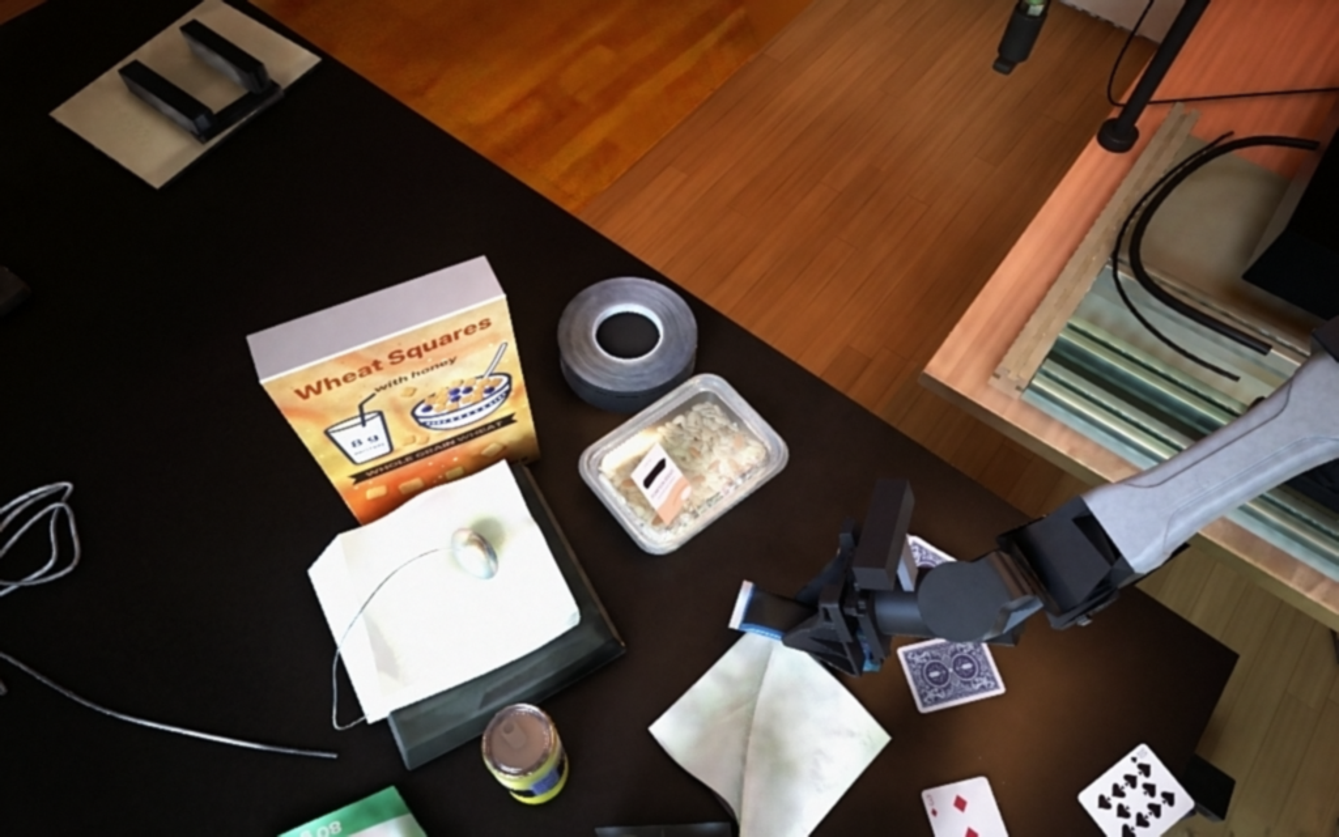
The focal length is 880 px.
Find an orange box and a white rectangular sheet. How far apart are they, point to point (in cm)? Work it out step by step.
Orange box: pixel (383, 391), depth ≈ 73.4 cm
White rectangular sheet: pixel (744, 738), depth ≈ 80.3 cm
Gap in the image plane ≈ 43.7 cm
Depth gap = 80.3 - 73.4 = 6.9 cm
Total distance = sqrt(gap in the image plane^2 + depth gap^2) = sqrt(43.7^2 + 6.9^2) = 44.2 cm
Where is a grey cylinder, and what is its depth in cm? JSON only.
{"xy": [603, 403], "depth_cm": 97.1}
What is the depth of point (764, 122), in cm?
227.0
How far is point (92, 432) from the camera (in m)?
0.951
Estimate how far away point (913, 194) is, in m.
2.161
